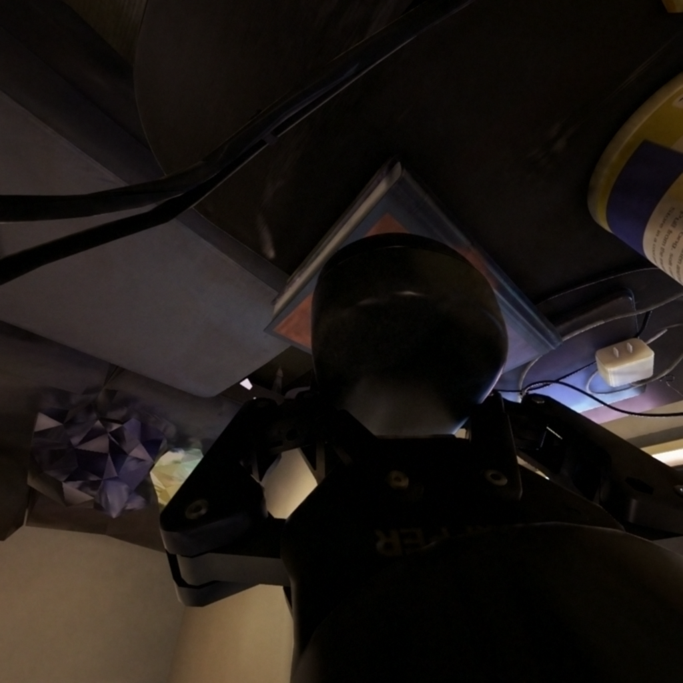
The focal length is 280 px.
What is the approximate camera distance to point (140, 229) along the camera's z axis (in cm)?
9.2

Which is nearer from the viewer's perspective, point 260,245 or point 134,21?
point 260,245

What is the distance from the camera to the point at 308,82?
79 millimetres

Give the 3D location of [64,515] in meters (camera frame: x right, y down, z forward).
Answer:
(-1.150, 0.724, 1.154)

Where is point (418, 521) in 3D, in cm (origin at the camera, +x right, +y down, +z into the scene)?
(1.8, 4.3, 6.6)

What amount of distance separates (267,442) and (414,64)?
0.216 m

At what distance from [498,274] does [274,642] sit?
1.399 meters

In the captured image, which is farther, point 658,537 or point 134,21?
point 134,21

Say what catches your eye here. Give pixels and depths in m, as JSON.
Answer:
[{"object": "white power adapter", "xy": [634, 365], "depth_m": 0.309}, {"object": "long white cable", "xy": [672, 297], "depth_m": 0.250}, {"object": "black rounded shell", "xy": [436, 337], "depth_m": 0.083}]

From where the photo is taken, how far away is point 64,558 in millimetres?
1280

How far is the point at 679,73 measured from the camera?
0.529 feet

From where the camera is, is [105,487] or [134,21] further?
[105,487]

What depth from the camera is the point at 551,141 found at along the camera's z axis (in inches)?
7.40

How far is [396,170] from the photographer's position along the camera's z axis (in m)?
0.176

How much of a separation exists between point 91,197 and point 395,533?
109 millimetres

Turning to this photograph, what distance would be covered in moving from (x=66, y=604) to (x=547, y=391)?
2.031 meters

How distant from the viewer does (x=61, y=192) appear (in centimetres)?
47.2

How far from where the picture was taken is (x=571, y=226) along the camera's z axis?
234mm
